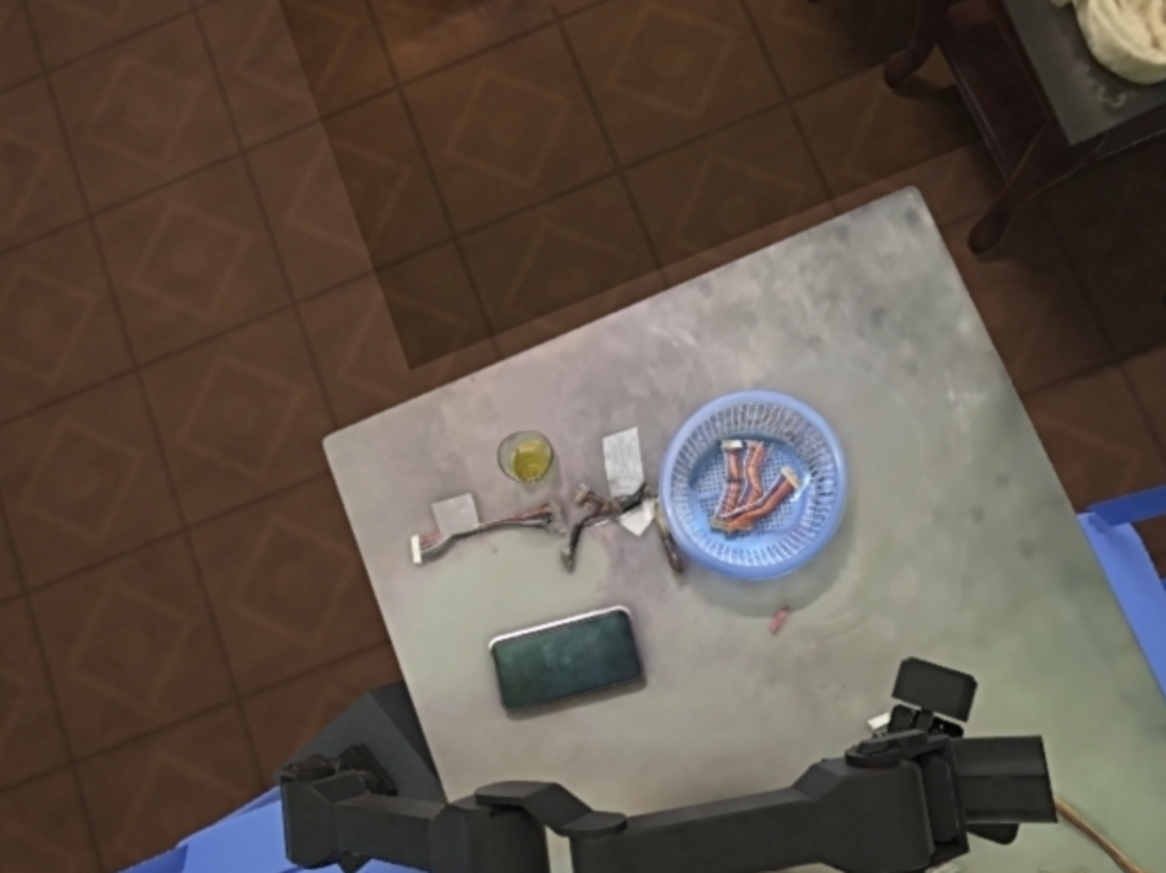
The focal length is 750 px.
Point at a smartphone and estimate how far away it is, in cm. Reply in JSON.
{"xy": [526, 676], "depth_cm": 78.6}
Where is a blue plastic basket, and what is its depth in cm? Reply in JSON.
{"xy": [673, 511], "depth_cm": 75.7}
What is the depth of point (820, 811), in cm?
46.3
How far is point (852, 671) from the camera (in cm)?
77.1
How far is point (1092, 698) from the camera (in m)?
0.749
